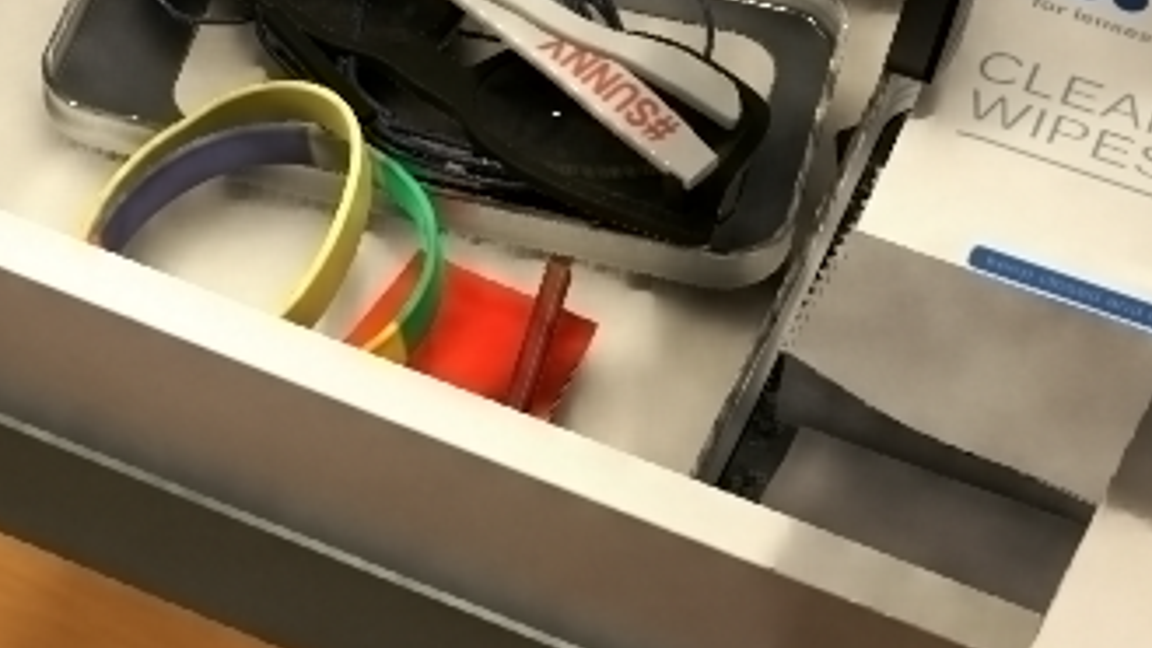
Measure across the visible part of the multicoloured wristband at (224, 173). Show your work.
Real size ≈ 4.8 cm
Edges: (102, 216), (339, 133)
Size in the image = √((339 − 102)² + (216 − 133)²) = 251 px
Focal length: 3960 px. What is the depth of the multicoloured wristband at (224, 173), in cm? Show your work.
Depth = focal length × real size ÷ size in the image = 3960 × 4.8 ÷ 251 = 75.7 cm
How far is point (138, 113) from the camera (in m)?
0.796
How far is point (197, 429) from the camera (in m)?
0.691
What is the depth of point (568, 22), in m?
0.765
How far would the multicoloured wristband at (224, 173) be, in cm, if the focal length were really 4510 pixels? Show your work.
Depth = focal length × real size ÷ size in the image = 4510 × 4.8 ÷ 251 = 86.2 cm
